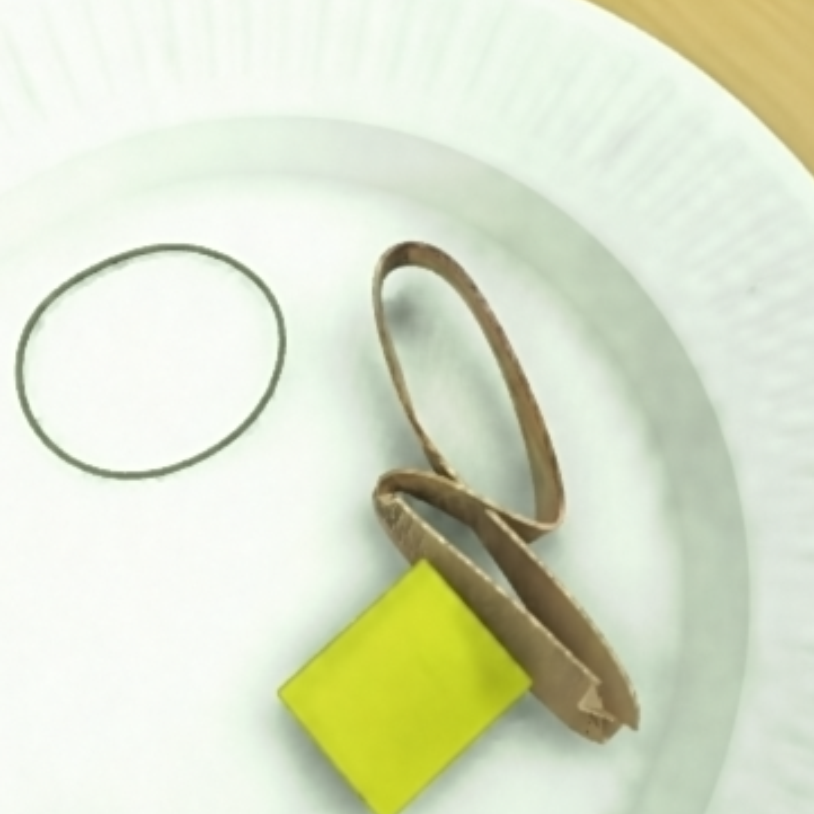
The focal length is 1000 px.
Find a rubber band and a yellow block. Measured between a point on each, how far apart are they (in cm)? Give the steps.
Rubber band: at (551, 648), depth ≈ 15.7 cm
Yellow block: at (431, 704), depth ≈ 15.7 cm
Gap across the image ≈ 2.1 cm
Depth gap = 15.7 − 15.7 = 0.0 cm
Total distance = √(gap across the image² + depth gap²) = √(2.1² + 0.0²) = 2.1 cm
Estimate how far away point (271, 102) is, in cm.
18.4
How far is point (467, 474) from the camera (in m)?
0.179
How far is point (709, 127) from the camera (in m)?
0.173
